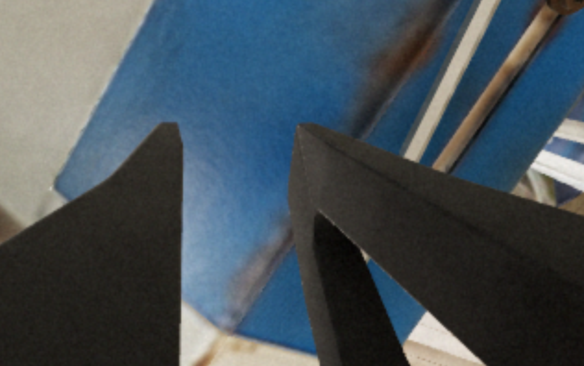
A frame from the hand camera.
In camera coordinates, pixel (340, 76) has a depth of 6.0 inches.
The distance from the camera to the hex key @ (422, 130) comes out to 6.2 inches.
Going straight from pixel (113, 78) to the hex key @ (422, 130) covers 3.2 inches.
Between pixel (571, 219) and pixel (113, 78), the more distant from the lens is pixel (113, 78).
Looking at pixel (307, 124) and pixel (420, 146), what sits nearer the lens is pixel (307, 124).
